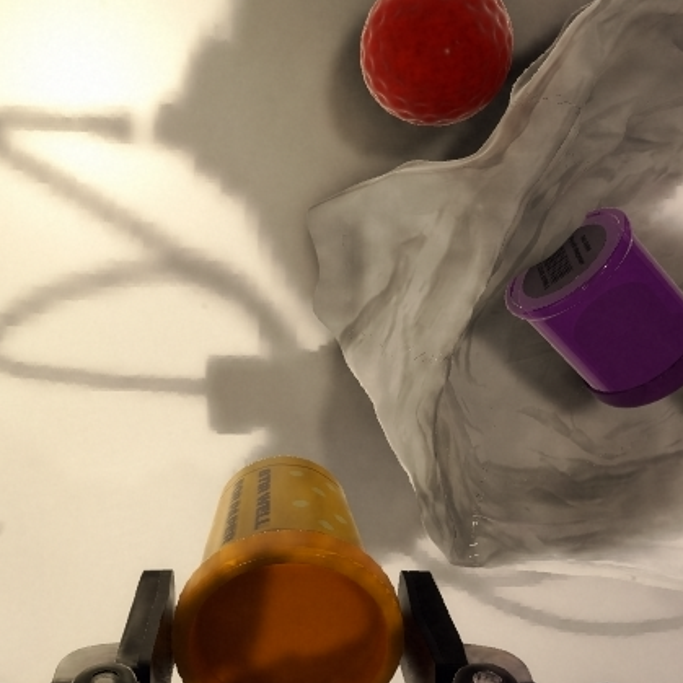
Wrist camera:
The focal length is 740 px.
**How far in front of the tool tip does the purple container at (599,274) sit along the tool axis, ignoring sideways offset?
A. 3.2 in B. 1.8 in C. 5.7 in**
A

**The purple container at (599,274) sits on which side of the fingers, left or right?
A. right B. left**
A

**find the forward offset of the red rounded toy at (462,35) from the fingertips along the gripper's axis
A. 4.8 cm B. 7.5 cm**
B

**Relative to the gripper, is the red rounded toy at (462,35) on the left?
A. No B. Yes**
A

